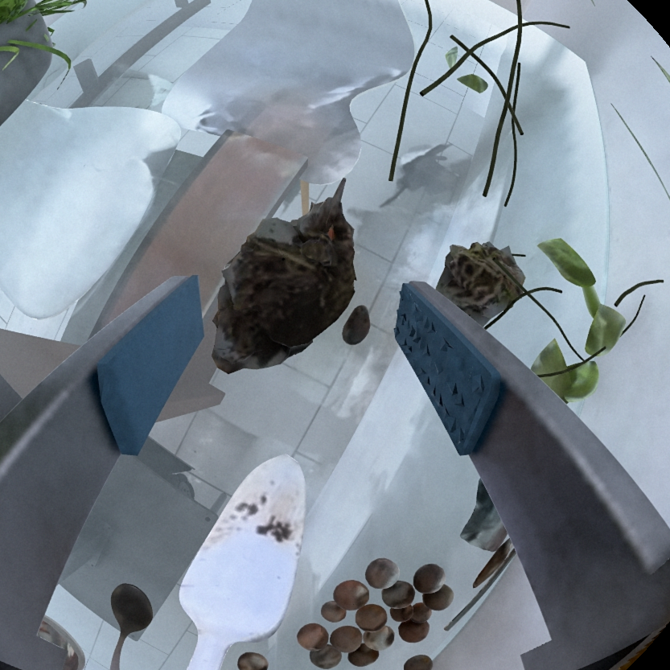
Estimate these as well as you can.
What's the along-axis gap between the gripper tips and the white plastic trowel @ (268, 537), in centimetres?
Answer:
1.2cm
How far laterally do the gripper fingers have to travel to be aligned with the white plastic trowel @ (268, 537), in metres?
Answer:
0.020m left
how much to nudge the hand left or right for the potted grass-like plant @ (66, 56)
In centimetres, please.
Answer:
27.1cm left
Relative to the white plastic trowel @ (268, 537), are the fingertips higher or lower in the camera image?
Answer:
higher
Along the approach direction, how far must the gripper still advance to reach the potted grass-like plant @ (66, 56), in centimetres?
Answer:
22.8cm
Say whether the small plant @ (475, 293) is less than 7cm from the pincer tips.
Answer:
no
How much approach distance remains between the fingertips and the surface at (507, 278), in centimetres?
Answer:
6.9cm
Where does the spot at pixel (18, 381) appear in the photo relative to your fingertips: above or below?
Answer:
below
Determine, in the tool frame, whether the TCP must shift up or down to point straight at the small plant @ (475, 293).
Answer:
down
